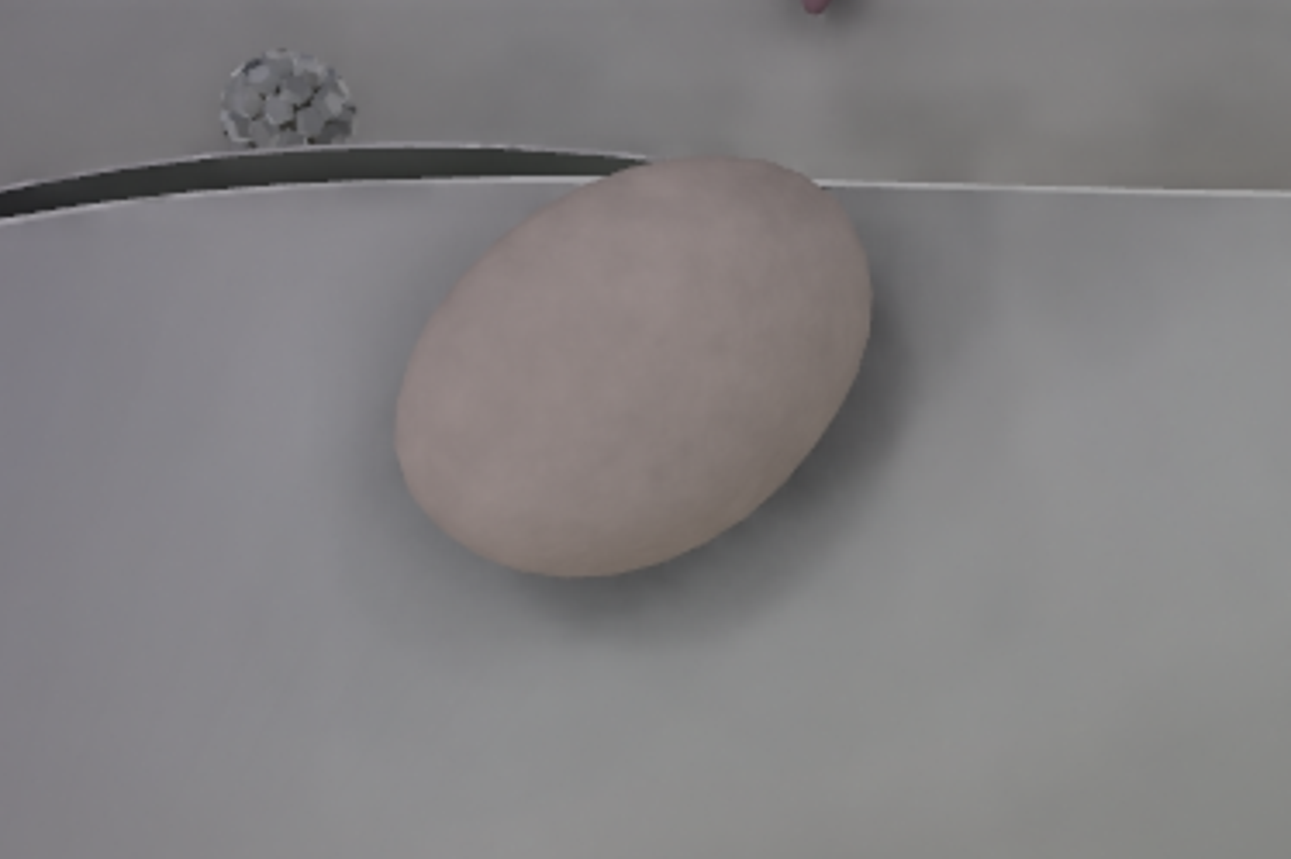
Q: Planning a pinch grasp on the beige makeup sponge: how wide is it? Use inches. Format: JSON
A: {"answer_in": 2}
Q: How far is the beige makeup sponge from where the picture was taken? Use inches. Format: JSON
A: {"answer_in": 7}
